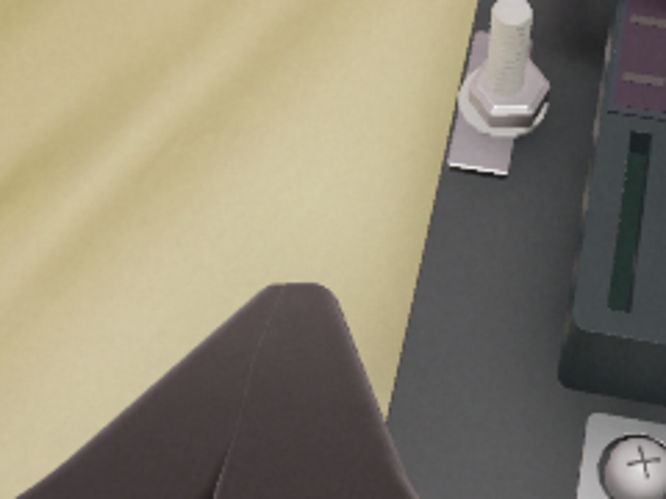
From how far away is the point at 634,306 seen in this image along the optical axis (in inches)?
4.35

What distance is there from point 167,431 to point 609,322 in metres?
0.06

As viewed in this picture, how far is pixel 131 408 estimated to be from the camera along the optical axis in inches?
2.37

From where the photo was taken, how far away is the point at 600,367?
0.378 feet

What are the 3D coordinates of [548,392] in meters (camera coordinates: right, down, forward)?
(0.020, 0.014, 0.121)

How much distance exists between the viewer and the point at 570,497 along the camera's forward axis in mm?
116

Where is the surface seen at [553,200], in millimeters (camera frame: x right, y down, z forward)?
(23, -5, 131)

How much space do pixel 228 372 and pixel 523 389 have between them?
61mm

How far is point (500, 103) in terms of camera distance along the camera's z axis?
0.432ft

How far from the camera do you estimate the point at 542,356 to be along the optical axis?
0.403 feet

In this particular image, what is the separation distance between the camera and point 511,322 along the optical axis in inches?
4.91

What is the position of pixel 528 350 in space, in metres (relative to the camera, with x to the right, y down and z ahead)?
(0.019, 0.010, 0.123)

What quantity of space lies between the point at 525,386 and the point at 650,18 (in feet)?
0.13

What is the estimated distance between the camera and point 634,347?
11.0 cm

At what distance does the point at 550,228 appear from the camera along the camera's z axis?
0.425 ft
